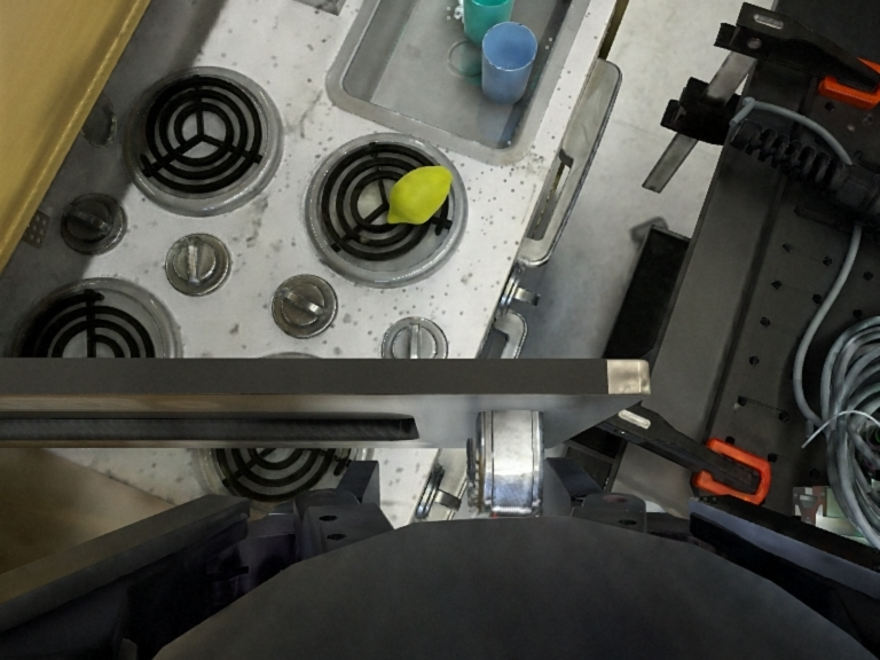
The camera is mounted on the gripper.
What's the lateral misalignment of point [528, 400] relative to the jaws in inches? Return JSON. Positive means right.
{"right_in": 0.7}
Distance and direction, both horizontal and vertical, from the gripper's aim to the yellow lemon in inches? Return JSON. Use signs: + is right and up.
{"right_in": -1.1, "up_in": 5.0}
gripper to point [801, 230] move?? left right up down fwd back
[inches] Return JSON. Count right and up and forward as positive.
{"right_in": 8.5, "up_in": 3.6, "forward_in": 11.1}
Do you need to move left to be aligned with point [727, 244]? Return JSON.
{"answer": false}
